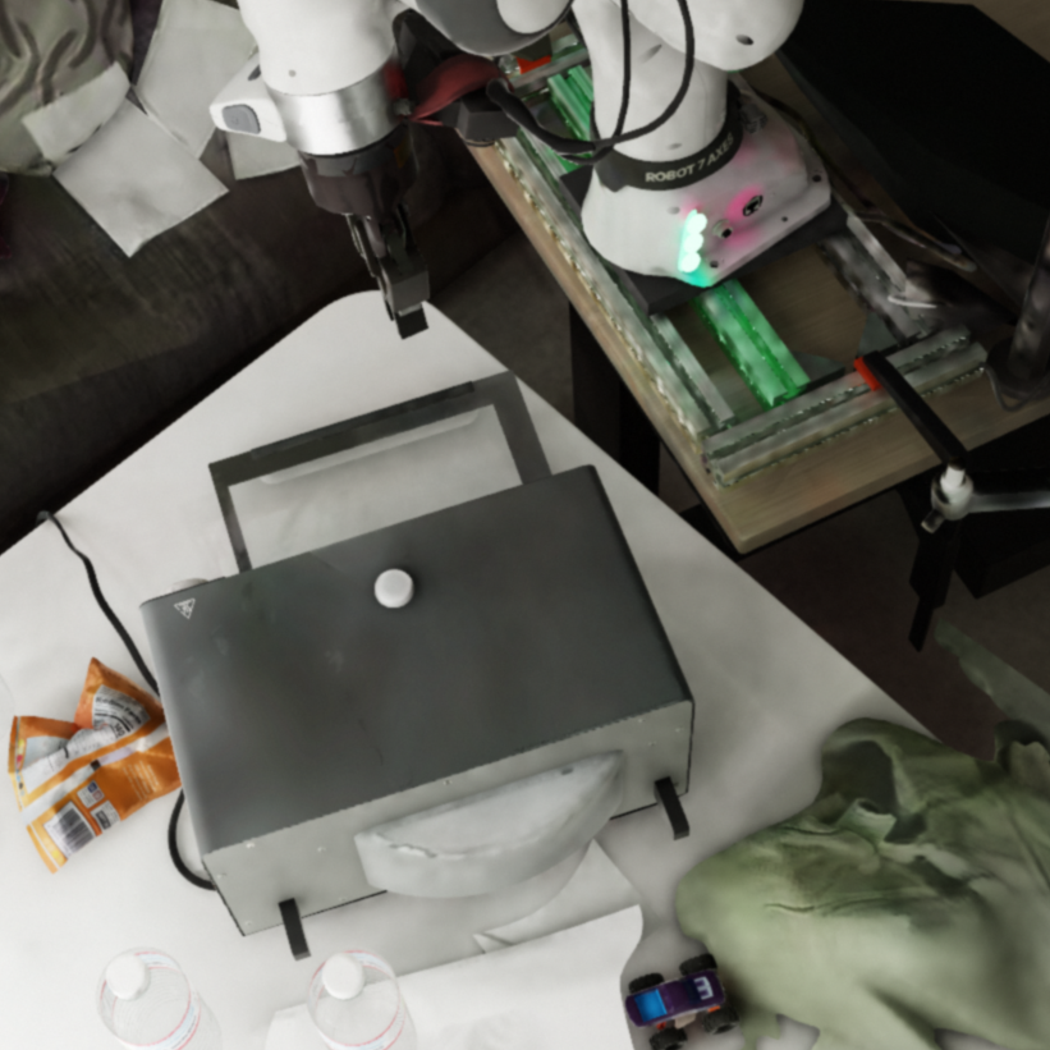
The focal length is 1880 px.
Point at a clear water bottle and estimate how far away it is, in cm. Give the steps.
Position in the image: (170, 1010)
Edges: (121, 1044), (196, 991)
Size in the image = √((196 − 121)² + (1044 − 991)²) = 92 px
True size ≈ 6.3 cm
Depth = focal length × true size / size in the image = 1880 × 6.3 / 92 = 128.7 cm
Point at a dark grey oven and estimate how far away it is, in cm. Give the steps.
Position in the image: (375, 753)
Edges: (170, 738), (645, 586)
Size in the image = √((645 − 170)² + (738 − 586)²) = 499 px
True size ≈ 35.4 cm
Depth = focal length × true size / size in the image = 1880 × 35.4 / 499 = 133.4 cm
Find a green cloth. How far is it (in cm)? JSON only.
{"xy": [939, 918], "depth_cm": 131.2}
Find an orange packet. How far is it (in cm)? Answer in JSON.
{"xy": [91, 775], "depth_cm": 149.3}
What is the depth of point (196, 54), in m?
2.424
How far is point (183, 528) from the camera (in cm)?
165.4
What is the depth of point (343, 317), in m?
1.762
